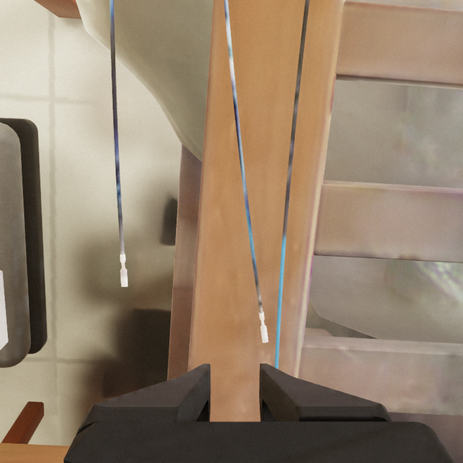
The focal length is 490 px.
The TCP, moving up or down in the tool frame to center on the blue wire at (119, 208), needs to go 5.6 centimeters up.
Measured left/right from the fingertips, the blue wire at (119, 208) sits 4.6 centimeters to the left.
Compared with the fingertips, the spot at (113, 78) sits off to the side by 4.6 centimeters to the left.
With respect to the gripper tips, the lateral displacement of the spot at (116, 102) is 4.6 centimeters to the left.
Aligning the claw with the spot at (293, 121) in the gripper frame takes 2.3 centimeters to the right and 9.1 centimeters up.
